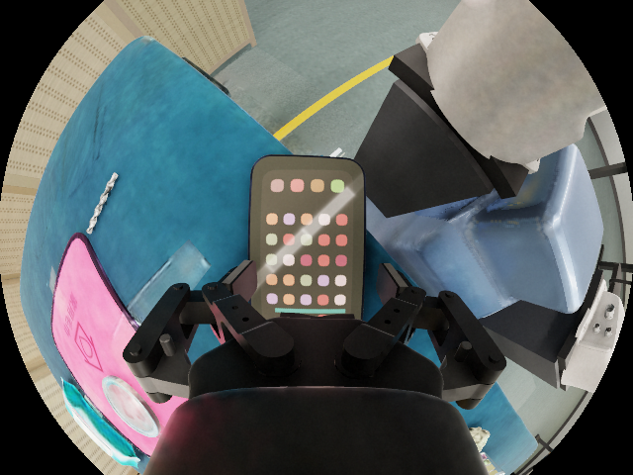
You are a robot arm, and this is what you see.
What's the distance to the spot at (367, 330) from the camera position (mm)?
I'd estimate 65mm.
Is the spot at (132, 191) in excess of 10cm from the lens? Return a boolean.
true
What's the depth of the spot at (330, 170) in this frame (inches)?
The spot at (330, 170) sits about 5.9in away.
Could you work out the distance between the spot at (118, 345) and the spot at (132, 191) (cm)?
~17.3cm
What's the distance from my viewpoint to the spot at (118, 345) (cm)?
15.4cm.
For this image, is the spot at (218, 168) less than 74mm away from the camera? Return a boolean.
false
